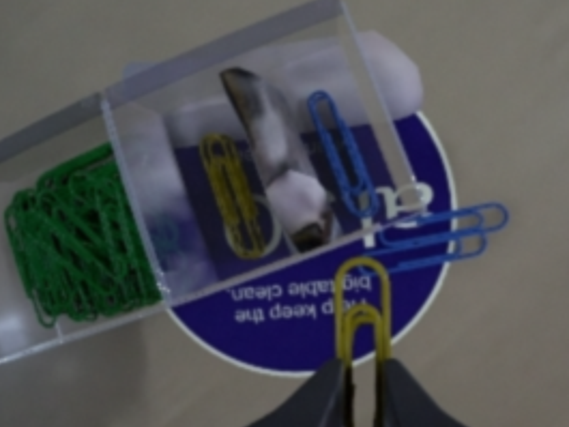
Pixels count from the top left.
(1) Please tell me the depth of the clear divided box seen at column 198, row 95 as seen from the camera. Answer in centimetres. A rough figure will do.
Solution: The depth is 22 cm.
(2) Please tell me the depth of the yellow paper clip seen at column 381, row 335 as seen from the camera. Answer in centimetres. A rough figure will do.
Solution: The depth is 11 cm.
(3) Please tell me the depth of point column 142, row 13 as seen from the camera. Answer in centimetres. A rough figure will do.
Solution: The depth is 23 cm.
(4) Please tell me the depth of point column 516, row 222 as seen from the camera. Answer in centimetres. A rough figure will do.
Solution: The depth is 20 cm.
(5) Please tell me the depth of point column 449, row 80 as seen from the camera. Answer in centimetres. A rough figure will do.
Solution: The depth is 21 cm.
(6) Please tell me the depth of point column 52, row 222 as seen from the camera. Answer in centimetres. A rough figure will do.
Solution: The depth is 21 cm.
